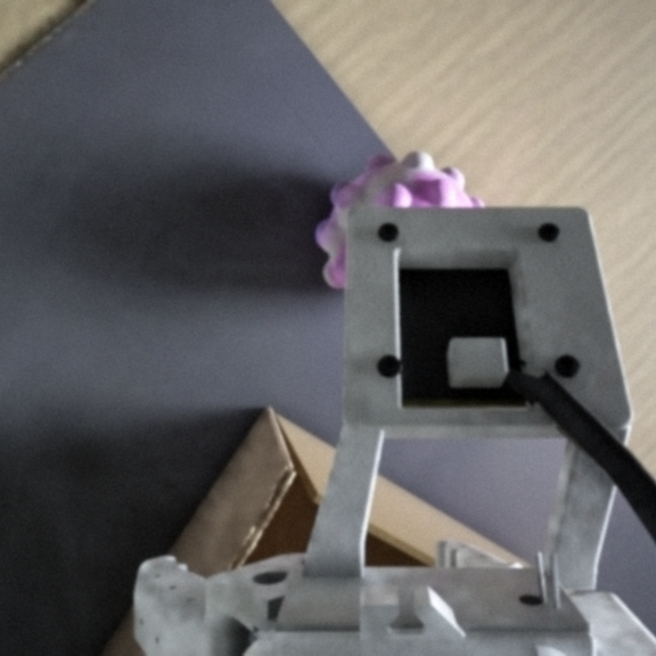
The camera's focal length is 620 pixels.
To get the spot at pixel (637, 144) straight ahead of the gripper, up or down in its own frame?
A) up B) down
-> A) up
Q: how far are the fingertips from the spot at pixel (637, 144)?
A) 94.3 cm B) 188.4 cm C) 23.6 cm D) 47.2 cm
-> C) 23.6 cm
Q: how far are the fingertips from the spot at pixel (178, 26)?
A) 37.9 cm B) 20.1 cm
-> B) 20.1 cm
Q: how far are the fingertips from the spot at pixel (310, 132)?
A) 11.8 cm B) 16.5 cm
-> B) 16.5 cm
